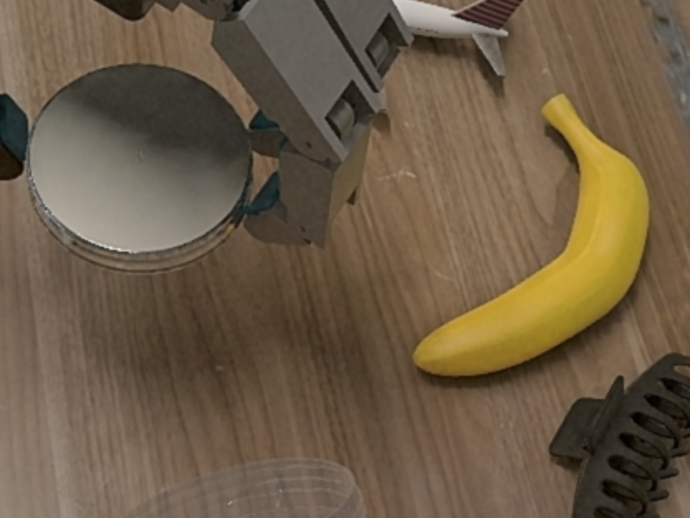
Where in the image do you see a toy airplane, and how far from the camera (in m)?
(431, 20), 0.674 m

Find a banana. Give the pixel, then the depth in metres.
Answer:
(555, 315), 0.599 metres

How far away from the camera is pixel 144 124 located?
0.496m

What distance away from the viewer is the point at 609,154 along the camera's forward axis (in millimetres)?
653

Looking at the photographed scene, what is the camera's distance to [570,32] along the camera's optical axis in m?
0.714

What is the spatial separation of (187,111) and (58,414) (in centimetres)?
15.9

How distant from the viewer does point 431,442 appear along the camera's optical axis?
0.592m

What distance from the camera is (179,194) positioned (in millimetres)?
484

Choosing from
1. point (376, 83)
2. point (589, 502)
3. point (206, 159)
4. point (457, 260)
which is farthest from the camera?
point (457, 260)

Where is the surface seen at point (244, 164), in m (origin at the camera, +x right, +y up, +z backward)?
(-0.038, 0.036, -0.494)

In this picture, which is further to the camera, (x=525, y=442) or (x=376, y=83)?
(x=525, y=442)

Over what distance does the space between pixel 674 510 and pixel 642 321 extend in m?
0.097

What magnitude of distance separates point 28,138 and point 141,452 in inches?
6.16

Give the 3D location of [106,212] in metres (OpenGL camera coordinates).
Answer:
(-0.088, 0.017, -0.477)

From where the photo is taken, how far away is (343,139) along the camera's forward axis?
436 millimetres

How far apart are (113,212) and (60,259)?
138mm

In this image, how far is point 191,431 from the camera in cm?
57.7

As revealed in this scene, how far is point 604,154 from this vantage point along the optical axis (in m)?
0.653
